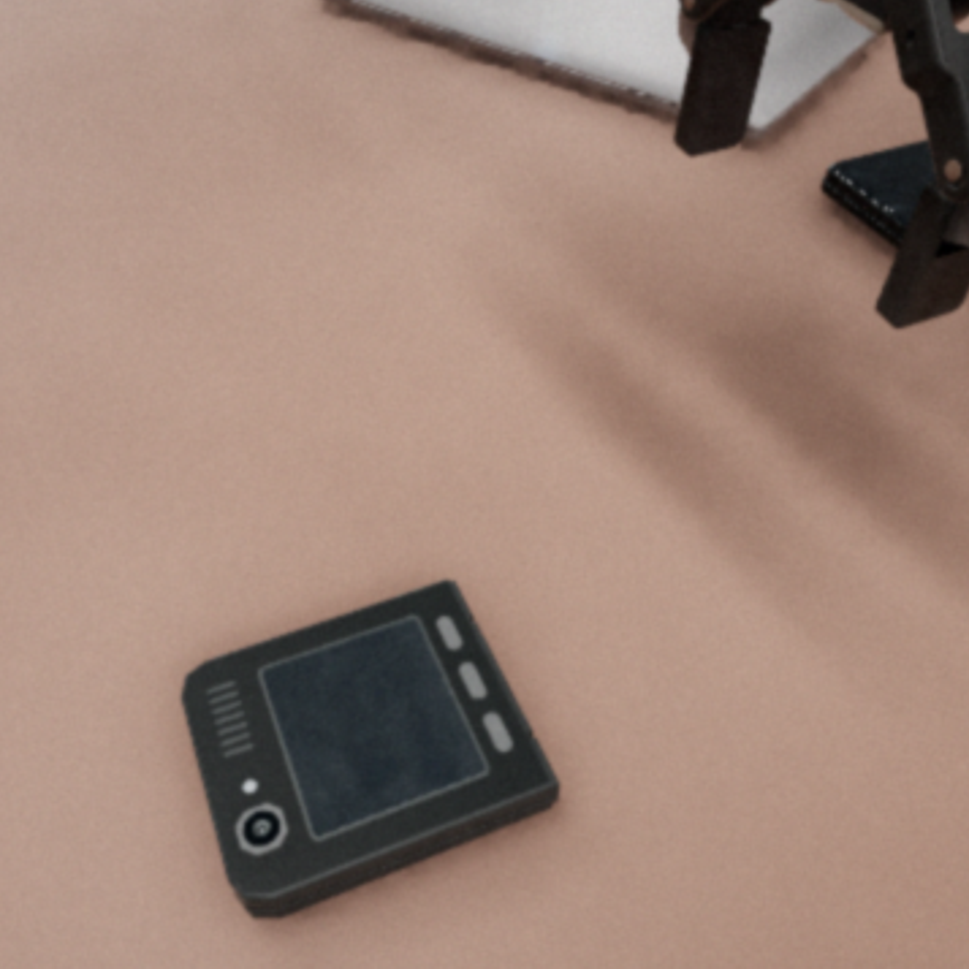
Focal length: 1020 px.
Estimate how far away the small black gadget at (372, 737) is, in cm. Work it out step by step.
True span ≈ 8.3 cm
Endpoints: (209, 803), (507, 684)
Apparent span = √((507 - 209)² + (803 - 684)²) = 321 px
Distance from the camera = focal length × true span / apparent span = 1020 × 8.3 / 321 = 26.4 cm
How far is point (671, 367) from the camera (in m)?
0.39
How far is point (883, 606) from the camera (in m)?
0.31
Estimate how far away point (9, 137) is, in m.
0.53
